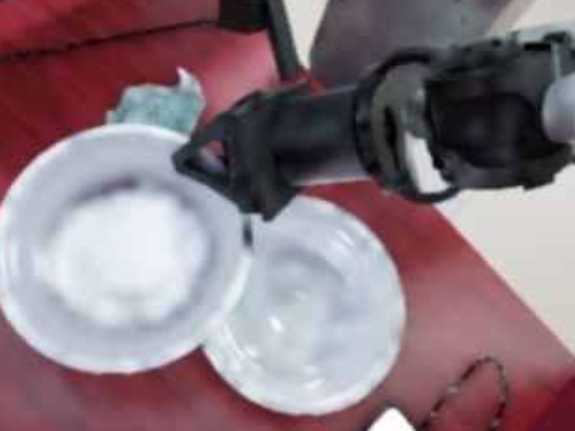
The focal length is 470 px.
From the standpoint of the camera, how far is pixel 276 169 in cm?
29.2

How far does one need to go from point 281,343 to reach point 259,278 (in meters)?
0.063

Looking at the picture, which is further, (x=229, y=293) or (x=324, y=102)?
(x=229, y=293)

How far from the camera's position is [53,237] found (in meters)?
0.348

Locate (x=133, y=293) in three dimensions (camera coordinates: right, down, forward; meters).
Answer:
(-0.117, 0.058, 0.354)

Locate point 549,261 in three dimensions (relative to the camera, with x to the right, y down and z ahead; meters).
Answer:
(0.763, 0.129, 1.471)

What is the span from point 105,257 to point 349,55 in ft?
1.381

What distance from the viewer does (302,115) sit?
27.8cm

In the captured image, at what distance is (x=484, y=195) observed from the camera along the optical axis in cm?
151.8

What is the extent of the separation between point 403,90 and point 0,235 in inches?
18.62

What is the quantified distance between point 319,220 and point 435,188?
1.987ft

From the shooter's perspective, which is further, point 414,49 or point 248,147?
point 248,147

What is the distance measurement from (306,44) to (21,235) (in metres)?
1.463

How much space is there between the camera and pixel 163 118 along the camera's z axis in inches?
18.00

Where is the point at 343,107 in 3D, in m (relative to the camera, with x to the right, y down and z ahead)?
(0.031, -0.061, 0.265)

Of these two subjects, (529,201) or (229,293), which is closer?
(229,293)

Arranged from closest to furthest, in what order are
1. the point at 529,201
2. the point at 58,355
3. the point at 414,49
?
the point at 414,49 → the point at 58,355 → the point at 529,201

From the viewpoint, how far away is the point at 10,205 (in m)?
0.308

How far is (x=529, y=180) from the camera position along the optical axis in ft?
0.764

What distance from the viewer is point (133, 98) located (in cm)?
48.5

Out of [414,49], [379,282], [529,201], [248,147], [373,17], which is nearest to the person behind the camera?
[414,49]

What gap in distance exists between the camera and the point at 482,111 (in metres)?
0.228
